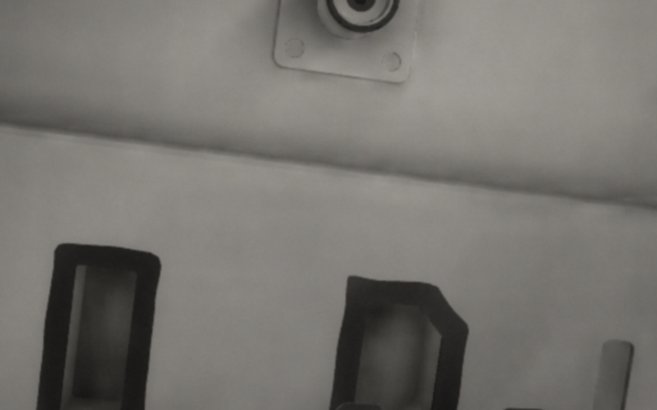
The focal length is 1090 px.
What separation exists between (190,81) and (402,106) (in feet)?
0.09

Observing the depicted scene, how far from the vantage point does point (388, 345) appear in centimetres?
14.7

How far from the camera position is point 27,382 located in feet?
0.43

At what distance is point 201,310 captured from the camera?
0.13m

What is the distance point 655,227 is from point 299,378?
48mm

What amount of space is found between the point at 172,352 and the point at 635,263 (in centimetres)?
5.9

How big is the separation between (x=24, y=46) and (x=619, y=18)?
3.00 inches

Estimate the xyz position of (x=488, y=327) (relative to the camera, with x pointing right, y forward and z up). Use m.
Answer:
(0.020, 0.136, -0.015)

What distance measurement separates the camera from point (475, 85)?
14.1 centimetres

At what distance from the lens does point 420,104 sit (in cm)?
14.1

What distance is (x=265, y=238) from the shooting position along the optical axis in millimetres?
133

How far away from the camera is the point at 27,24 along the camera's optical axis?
0.14 meters

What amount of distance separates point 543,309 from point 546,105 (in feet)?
0.09

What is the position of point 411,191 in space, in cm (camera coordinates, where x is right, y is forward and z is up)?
(1.0, 13.3, 0.2)

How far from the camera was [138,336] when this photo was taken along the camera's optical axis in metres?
0.13

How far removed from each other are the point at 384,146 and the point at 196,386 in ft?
0.13

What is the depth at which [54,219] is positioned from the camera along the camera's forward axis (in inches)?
5.14

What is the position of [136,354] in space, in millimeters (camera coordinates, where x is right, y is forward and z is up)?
(-23, 133, -18)
